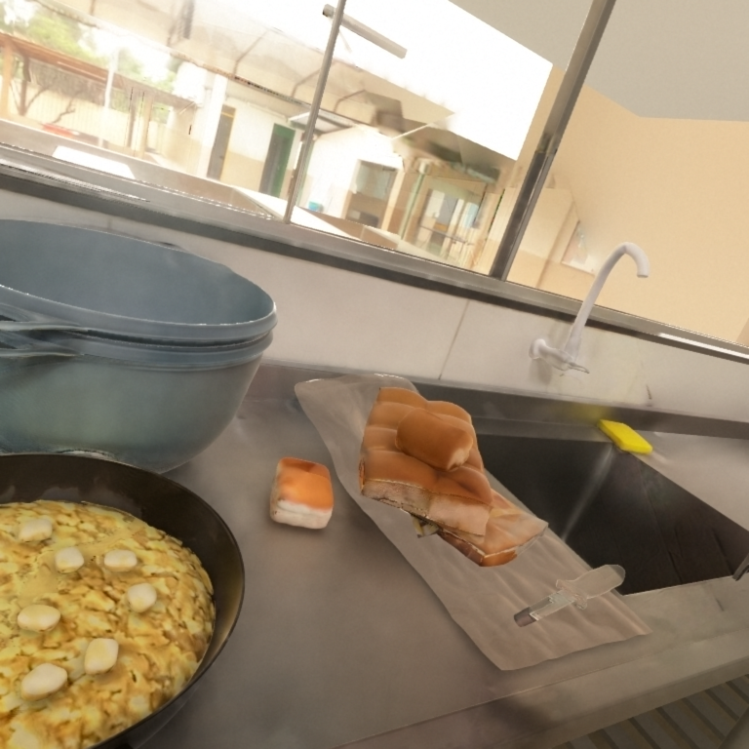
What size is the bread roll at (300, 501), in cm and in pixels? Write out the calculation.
True size ≈ 7.8 cm
Endpoints: (297, 526), (307, 461)
Apparent size = sqrt((307 - 297)^2 + (526 - 461)^2) = 66 px
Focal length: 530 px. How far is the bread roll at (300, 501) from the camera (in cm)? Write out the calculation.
Distance from the camera = focal length * true size / apparent size = 530 * 7.8 / 66 = 62.6 cm
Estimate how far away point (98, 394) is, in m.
0.44
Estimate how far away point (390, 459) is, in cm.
61.9
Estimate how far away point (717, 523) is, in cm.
104.0
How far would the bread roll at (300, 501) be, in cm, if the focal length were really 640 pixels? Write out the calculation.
Distance from the camera = focal length * true size / apparent size = 640 * 7.8 / 66 = 75.6 cm
